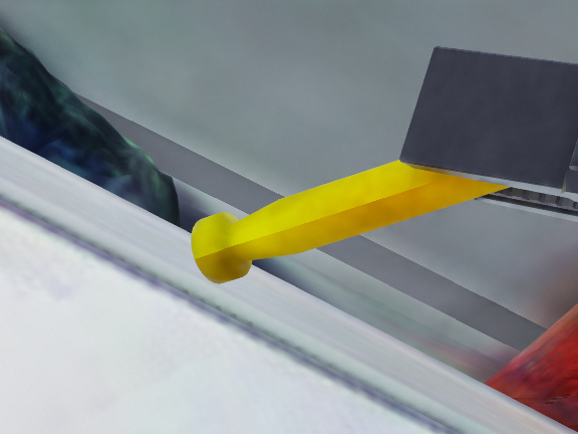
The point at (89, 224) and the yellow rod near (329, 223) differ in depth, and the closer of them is the yellow rod near (329, 223).
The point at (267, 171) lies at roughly 138.1 cm from the camera.
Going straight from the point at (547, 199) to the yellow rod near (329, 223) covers 4.6 cm.
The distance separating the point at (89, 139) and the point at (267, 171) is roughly 9.2 cm.
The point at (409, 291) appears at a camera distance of 137.4 cm.
